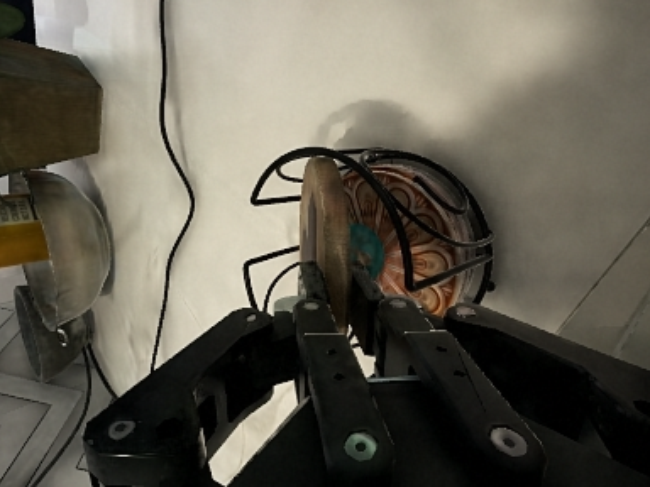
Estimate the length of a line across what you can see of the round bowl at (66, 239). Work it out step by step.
Physical size ≈ 22.2 cm
Opposite edges: (63, 322), (69, 181)
Size in pixels = √((69 - 63)² + (322 - 181)²) = 141 px
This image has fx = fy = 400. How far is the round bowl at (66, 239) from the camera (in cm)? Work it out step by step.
Distance = focal length · physical size / size in pixels = 400 · 22.2 / 141 = 63.0 cm
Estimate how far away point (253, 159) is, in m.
0.346
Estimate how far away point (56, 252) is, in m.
0.566
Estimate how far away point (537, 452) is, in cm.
6.7
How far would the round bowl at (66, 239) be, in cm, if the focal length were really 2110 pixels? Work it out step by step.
Distance = focal length · physical size / size in pixels = 2110 · 22.2 / 141 = 332.2 cm
